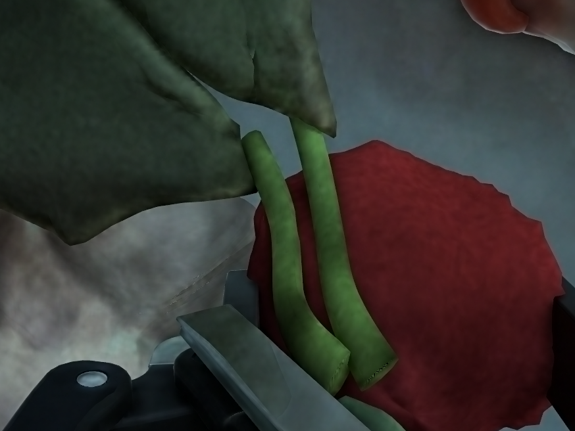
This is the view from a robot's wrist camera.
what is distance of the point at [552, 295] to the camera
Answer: Approximately 148mm
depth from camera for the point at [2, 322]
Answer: Approximately 203mm
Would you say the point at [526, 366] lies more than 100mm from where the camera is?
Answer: Yes
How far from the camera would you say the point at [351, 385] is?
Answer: Approximately 142mm
